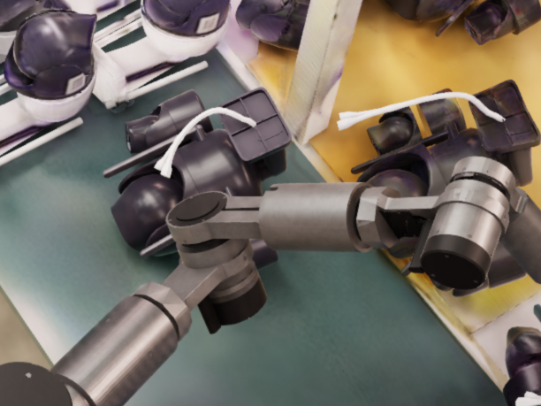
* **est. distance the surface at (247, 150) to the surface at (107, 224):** 0.20 meters
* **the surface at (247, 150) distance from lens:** 1.49 meters
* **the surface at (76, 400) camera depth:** 1.19 meters
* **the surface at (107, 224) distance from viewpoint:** 1.59 meters
